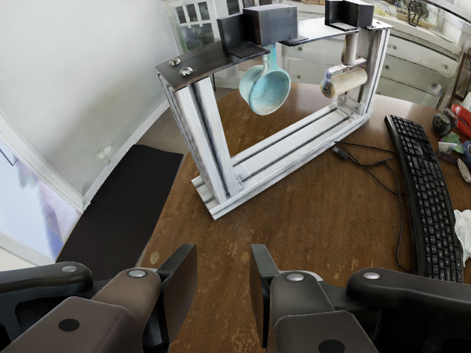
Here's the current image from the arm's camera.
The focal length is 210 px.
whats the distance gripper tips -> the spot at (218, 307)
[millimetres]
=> Approximately 269 mm.
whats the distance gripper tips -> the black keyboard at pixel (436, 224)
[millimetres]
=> Approximately 435 mm.
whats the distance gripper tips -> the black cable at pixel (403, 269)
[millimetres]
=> Approximately 369 mm.
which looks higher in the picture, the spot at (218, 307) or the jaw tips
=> The jaw tips.
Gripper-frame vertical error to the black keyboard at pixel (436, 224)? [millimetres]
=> Down 41 mm.
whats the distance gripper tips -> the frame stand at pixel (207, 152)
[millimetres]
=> Approximately 188 mm.
